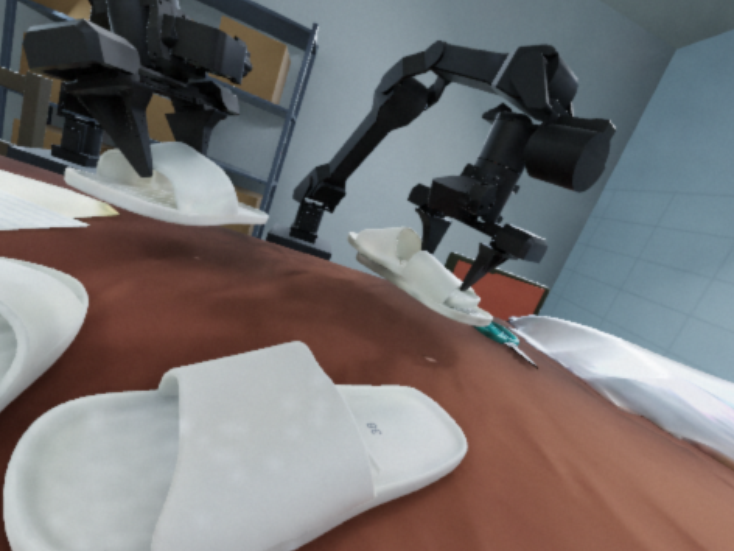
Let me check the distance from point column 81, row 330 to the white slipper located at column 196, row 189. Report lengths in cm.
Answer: ~15.9 centimetres
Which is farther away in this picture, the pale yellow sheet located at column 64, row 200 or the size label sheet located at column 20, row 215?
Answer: the pale yellow sheet
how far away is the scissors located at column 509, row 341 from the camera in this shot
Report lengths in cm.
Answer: ~54.3 centimetres
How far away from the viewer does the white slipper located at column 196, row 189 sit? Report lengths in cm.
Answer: ~32.5 centimetres
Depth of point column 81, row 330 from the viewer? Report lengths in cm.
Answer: ~22.1 centimetres
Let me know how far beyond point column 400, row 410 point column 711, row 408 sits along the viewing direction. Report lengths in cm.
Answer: ~19.0 centimetres
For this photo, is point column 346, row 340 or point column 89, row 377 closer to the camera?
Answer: point column 89, row 377
